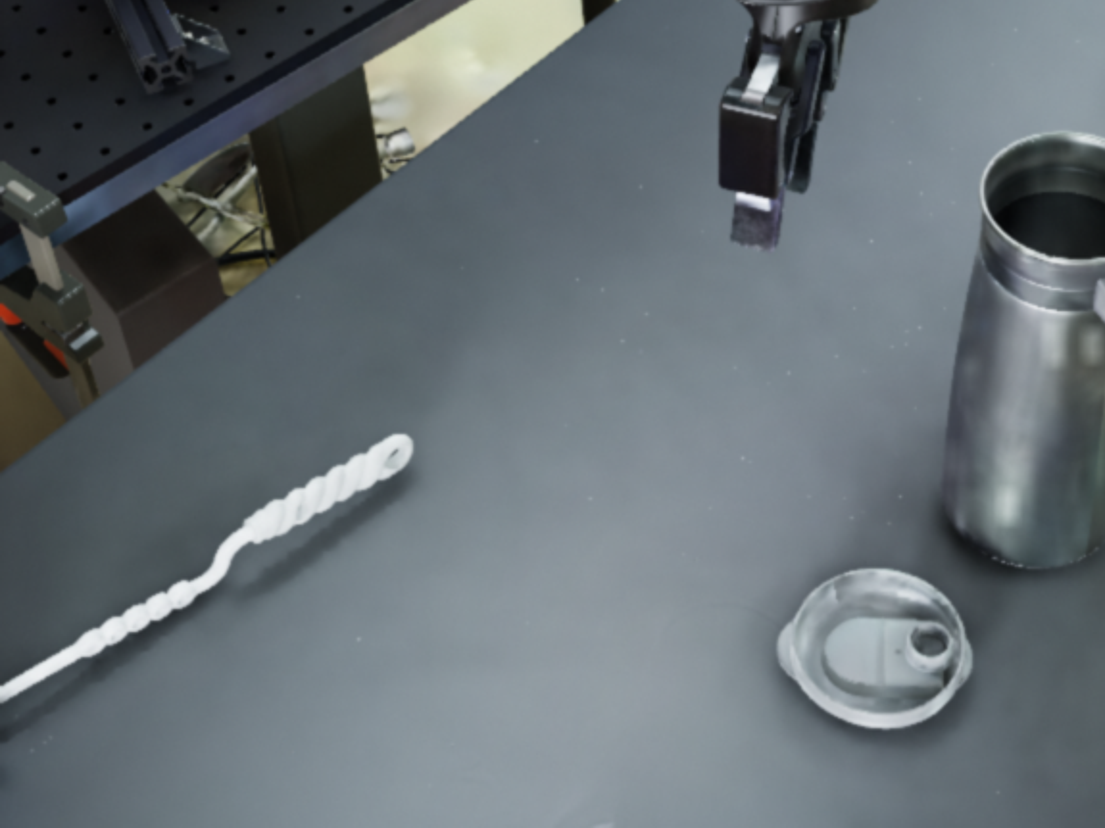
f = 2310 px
### Planning a pinch grasp: is the bottle lid @ (881, 652) narrower than the 0.2m finger gap?
yes

### Checking: how far is the bottle lid @ (881, 652) from my camera right now? Round it.
~1.15m

